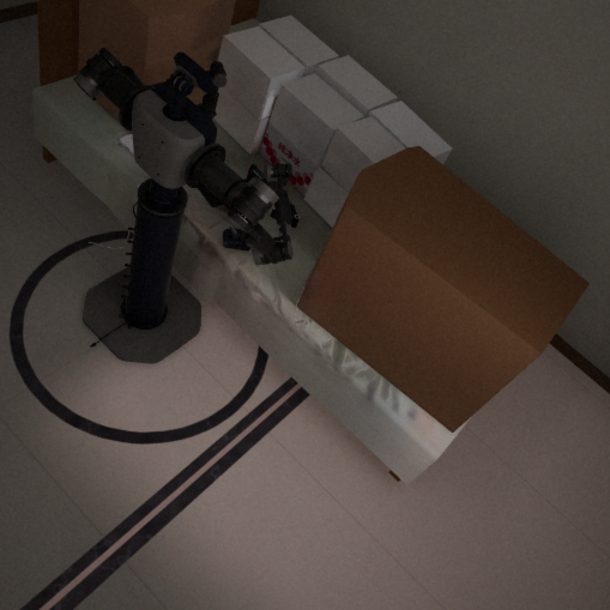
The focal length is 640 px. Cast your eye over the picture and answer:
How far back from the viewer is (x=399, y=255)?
2.189m

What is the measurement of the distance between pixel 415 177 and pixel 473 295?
0.546m

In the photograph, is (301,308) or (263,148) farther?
(263,148)

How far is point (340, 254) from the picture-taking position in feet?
7.722

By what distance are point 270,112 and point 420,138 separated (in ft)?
2.324

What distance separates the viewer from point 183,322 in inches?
119.42

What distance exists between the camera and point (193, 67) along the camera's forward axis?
2012 millimetres

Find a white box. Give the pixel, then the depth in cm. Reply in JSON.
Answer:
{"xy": [253, 132], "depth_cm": 305.0}

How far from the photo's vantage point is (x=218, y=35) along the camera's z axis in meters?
2.911

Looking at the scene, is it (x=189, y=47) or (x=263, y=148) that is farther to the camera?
(x=263, y=148)

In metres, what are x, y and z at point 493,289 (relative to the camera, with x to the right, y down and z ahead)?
(0.641, -0.053, 2.174)

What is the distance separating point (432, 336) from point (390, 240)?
0.398 metres

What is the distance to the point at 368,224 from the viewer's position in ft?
7.197

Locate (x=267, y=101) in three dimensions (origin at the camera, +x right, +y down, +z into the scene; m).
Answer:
(-0.170, -0.930, 2.909)

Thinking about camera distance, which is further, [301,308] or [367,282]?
[301,308]

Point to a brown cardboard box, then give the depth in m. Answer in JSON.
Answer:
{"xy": [410, 234], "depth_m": 2.214}

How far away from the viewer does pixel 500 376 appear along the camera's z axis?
7.298 feet

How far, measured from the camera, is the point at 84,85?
2228mm

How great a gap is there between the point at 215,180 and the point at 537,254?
120.3cm
